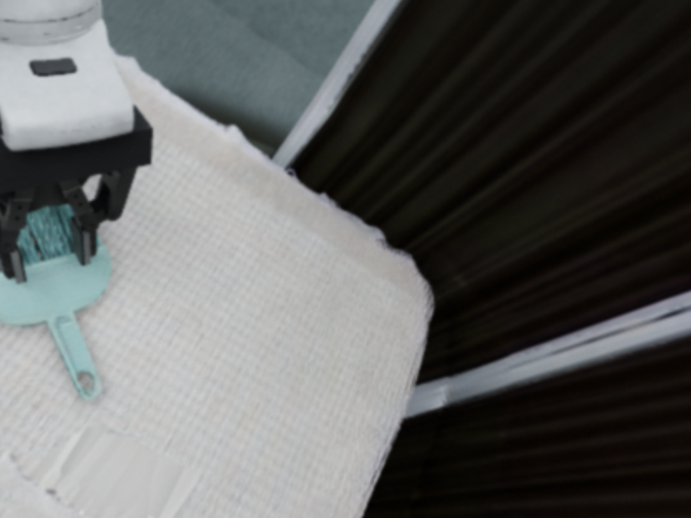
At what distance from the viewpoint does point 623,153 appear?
0.562 meters

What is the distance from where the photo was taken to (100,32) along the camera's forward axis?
0.303 meters

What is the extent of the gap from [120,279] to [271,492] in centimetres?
23.7

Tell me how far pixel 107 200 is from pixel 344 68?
1.168ft

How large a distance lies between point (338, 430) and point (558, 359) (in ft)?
1.073

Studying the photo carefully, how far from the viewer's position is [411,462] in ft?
2.916

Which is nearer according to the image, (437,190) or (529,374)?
(437,190)

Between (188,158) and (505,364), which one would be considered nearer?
(188,158)

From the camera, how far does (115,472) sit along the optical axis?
44.2 centimetres

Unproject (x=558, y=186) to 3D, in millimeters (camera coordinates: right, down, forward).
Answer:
(221, -75, 617)

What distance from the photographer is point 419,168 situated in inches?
27.81

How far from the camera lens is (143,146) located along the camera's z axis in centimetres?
32.1

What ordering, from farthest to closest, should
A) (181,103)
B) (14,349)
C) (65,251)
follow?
(181,103) > (65,251) > (14,349)

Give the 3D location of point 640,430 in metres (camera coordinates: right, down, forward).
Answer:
(0.298, 0.176, 0.595)

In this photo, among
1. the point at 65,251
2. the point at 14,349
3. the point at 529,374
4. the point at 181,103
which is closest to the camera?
the point at 14,349

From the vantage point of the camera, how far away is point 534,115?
59.4 cm

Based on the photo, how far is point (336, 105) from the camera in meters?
0.724

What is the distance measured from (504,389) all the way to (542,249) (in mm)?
225

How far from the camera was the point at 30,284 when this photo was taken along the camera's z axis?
0.465 metres

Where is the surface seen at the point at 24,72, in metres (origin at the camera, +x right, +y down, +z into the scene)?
(-0.156, -0.091, 0.270)

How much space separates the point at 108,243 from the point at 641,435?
56.1cm

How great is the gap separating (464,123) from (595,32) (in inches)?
6.08
